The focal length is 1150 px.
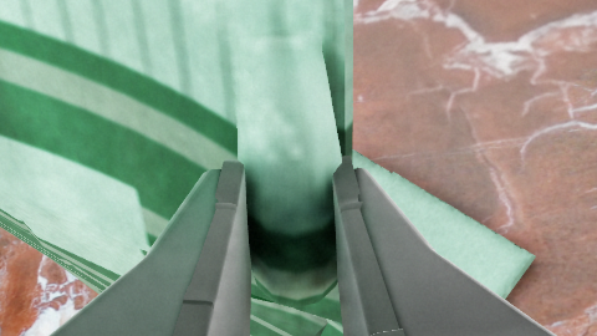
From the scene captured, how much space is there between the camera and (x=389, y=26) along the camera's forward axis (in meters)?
0.57

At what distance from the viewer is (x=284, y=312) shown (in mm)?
200

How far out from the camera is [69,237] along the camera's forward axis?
0.25 metres

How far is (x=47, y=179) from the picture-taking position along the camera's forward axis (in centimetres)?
20.2

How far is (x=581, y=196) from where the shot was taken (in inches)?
19.86

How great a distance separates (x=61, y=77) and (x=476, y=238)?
34.7 cm

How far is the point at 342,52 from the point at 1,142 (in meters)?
0.08

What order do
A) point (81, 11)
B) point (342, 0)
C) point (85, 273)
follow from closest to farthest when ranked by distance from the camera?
point (342, 0), point (81, 11), point (85, 273)

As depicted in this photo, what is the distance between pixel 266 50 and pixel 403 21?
437 millimetres

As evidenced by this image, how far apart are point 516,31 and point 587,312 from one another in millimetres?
144

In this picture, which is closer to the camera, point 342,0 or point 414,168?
point 342,0

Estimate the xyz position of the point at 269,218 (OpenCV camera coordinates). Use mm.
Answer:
(-4, 6, 141)

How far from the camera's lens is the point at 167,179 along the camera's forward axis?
180 mm

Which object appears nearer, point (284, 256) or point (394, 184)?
point (284, 256)

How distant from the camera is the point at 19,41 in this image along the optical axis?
0.18m

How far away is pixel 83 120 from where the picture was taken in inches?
7.22

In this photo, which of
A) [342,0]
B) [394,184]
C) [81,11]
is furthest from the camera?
[394,184]

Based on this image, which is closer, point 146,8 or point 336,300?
point 146,8

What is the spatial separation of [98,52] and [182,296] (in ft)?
0.25

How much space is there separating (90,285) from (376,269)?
0.28 m

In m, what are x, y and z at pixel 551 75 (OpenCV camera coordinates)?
(0.117, -0.043, 0.535)

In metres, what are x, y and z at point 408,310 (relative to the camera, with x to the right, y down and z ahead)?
(0.009, 0.012, 0.095)

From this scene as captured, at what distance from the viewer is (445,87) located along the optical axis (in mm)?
546
